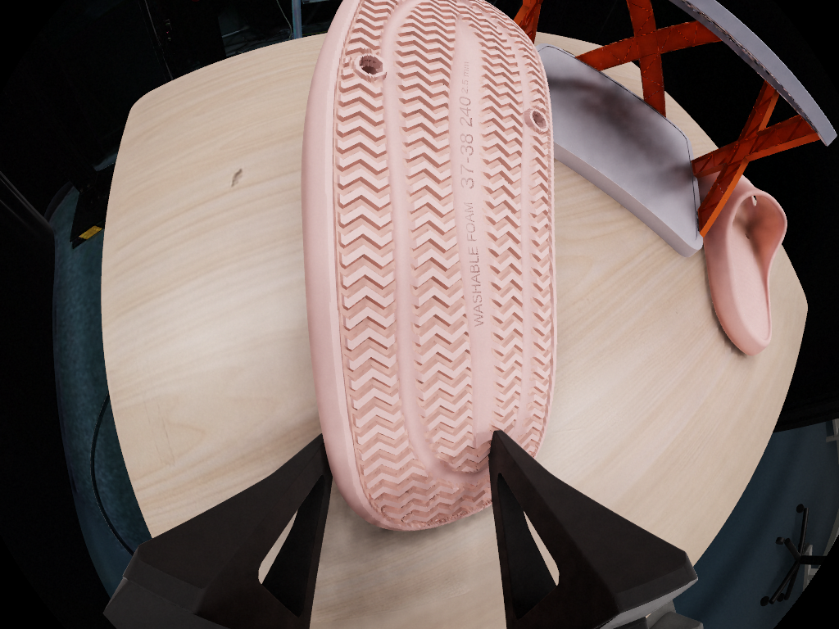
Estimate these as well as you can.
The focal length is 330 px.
lateral correction for the shoe rack @ [646, 178] (m; count right as positive)	0.202
Vertical gripper aim correction toward the shoe rack @ [646, 178] (wrist cam)	up
TCP move to the spot at pixel [521, 118] (L/R, U/D, F/B) (m; positive means right and down and forward)	[0.044, -0.113, 0.053]
the shoe rack @ [646, 178] approach depth from fingertips (m)	0.171
forward gripper travel left to the spot at pixel [573, 407] (m)	0.042
the spot at pixel [297, 373] L-R distance from jaws (m; count right as positive)	-0.053
